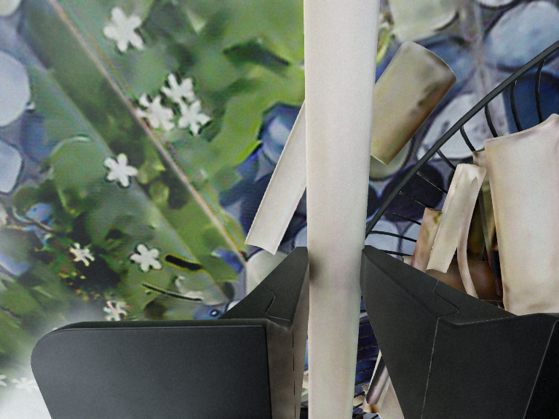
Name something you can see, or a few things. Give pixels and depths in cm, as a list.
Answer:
- wide bamboo stub (405,111): 17.3 cm
- long pale bamboo strip (340,150): 8.8 cm
- black wire basket (540,60): 11.6 cm
- large pale bamboo slat (520,164): 14.1 cm

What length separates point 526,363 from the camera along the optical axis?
38 millimetres

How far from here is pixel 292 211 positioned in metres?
0.206

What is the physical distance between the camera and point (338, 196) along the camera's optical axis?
0.304ft

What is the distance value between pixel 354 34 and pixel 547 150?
0.124 meters

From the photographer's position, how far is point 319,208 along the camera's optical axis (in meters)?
0.095

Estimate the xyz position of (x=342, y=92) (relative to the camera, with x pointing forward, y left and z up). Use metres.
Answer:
(0.082, -0.017, 0.032)

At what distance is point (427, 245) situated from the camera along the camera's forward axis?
167 mm

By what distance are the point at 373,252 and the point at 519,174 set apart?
0.102 metres

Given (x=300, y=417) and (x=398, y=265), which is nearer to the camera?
(x=398, y=265)

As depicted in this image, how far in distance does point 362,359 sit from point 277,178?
0.142m

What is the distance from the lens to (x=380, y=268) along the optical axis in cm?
8.4

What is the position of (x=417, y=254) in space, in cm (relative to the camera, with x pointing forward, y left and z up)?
(17.0, -7.8, -2.5)

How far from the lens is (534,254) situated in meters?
0.157

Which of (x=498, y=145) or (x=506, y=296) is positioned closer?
(x=498, y=145)

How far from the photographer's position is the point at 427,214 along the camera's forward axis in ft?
0.528

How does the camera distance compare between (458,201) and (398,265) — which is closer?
(398,265)

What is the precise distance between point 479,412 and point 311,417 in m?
0.104
